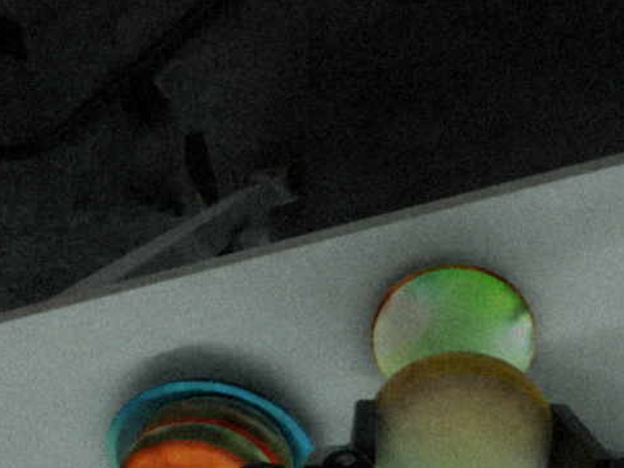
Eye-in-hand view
camera range to point (41,353): 9.2in
distance camera to point (120,34): 38.6in
depth reading for point (112,4): 38.2in
